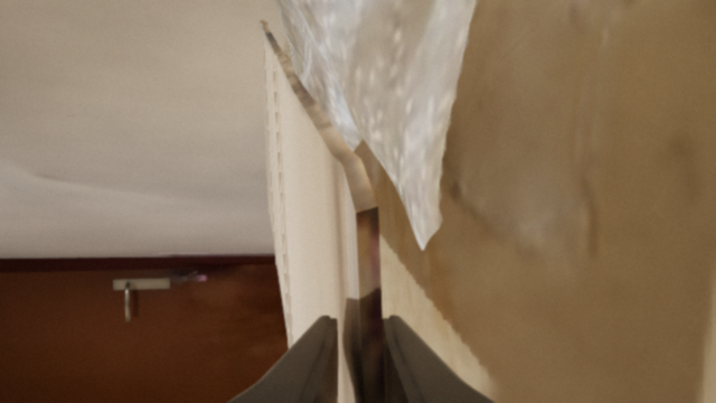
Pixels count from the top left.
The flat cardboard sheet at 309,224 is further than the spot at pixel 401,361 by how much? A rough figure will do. Roughly 8 centimeters
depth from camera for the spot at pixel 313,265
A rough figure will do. Roughly 16 centimeters
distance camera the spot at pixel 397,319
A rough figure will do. Roughly 10 centimeters
